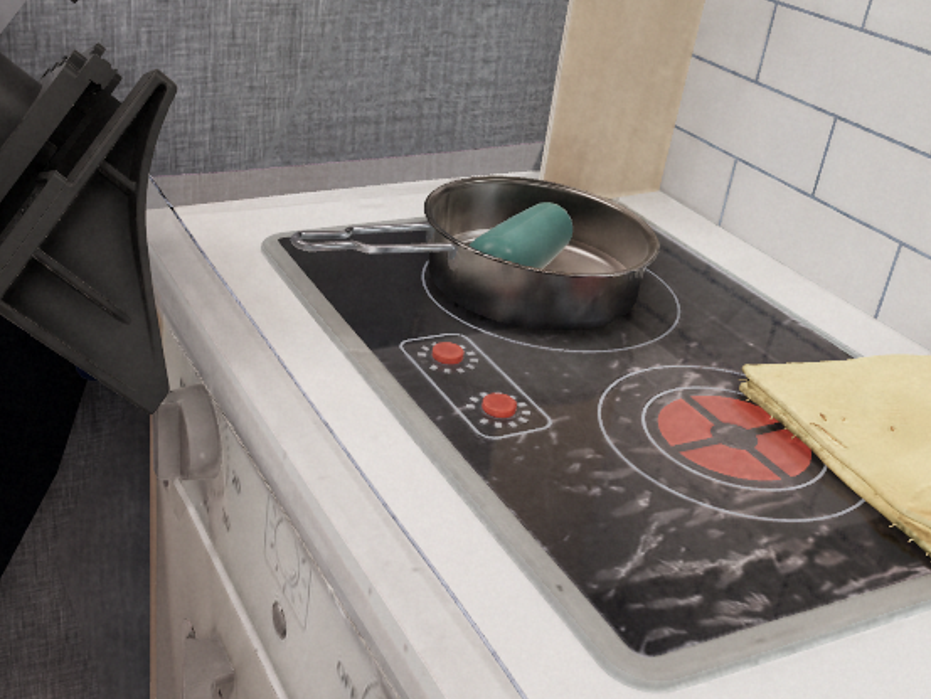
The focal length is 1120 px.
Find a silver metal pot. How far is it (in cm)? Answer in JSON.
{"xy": [495, 290], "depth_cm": 43.5}
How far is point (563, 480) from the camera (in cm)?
35.4
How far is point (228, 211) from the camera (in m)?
0.536
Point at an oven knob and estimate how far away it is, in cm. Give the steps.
Position in the image: (201, 458)
Edge pixels: (185, 387), (188, 479)
Span in pixels = √((188 − 185)² + (479 − 387)²) = 92 px
True span ≈ 3.8 cm
Depth = focal length × true span / span in pixels = 1120 × 3.8 / 92 = 46.3 cm
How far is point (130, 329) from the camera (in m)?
0.410
